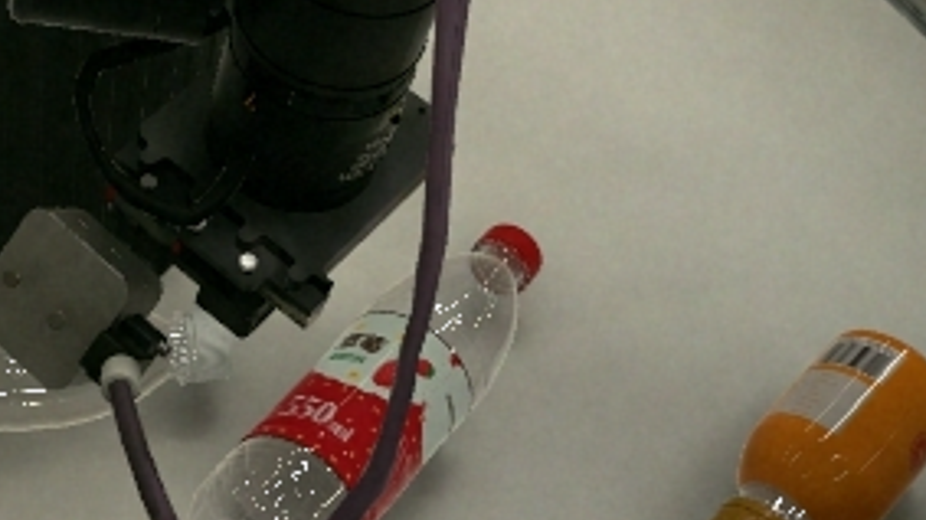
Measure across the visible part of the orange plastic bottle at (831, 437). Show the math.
Physical size ≈ 6.2 cm
Endpoints: (784, 396), (900, 497)
Size in the image = sqrt((900 - 784)^2 + (497 - 396)^2) = 154 px
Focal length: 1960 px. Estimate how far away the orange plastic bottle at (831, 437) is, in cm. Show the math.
Depth = focal length * physical size / size in the image = 1960 * 6.2 / 154 = 78.9 cm
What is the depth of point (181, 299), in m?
0.924
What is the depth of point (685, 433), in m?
0.887
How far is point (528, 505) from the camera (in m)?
0.847
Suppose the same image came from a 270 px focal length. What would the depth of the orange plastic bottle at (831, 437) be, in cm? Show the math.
Depth = focal length * physical size / size in the image = 270 * 6.2 / 154 = 10.9 cm
